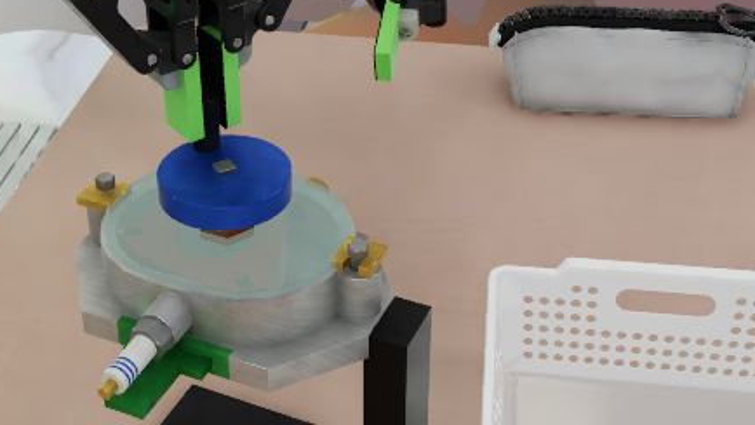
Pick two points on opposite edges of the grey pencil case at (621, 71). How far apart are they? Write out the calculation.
Actual size: about 9.1 cm
Edge pixels: (621, 6), (621, 114)
Size in pixels = 114 - 6 = 108 px
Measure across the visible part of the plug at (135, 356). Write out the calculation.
Actual size: about 4.3 cm
Edge pixels: (102, 398), (161, 325)
Size in pixels = sqrt((161 - 102)^2 + (398 - 325)^2) = 94 px
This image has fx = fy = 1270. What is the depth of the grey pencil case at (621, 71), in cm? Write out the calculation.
Depth = focal length * actual size / size in pixels = 1270 * 9.1 / 108 = 107.0 cm
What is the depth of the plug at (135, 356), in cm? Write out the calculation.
Depth = focal length * actual size / size in pixels = 1270 * 4.3 / 94 = 58.1 cm
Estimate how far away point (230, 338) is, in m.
0.58
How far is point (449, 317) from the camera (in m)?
0.86
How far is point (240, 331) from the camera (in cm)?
57.7
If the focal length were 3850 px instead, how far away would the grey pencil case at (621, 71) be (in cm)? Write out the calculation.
Depth = focal length * actual size / size in pixels = 3850 * 9.1 / 108 = 324.4 cm
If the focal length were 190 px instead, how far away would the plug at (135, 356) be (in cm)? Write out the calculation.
Depth = focal length * actual size / size in pixels = 190 * 4.3 / 94 = 8.7 cm
